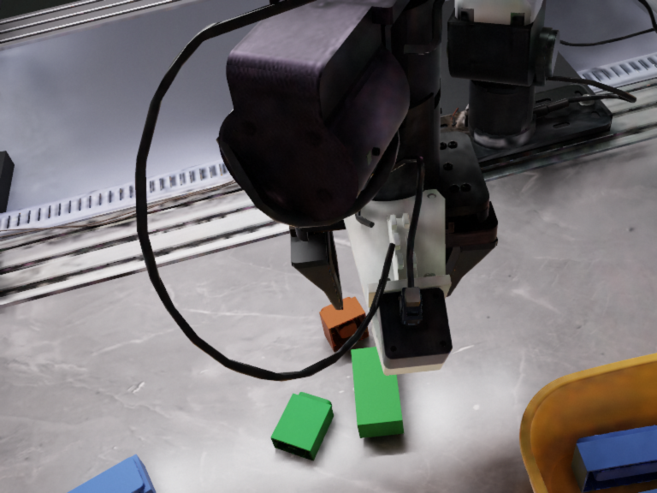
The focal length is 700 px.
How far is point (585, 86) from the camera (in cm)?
71.6
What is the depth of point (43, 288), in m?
0.651
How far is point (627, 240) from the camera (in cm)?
60.0
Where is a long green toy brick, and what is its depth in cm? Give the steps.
Pixel: (378, 393)
Opposite edges: (371, 347), (381, 435)
Size in pixels = √((381 - 371)² + (435 - 347)²) = 89 px
True size ≈ 6.6 cm
Depth = focal length · true size / size in pixels = 700 · 6.6 / 89 = 51.9 cm
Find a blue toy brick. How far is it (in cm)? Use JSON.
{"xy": [588, 463], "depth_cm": 43.7}
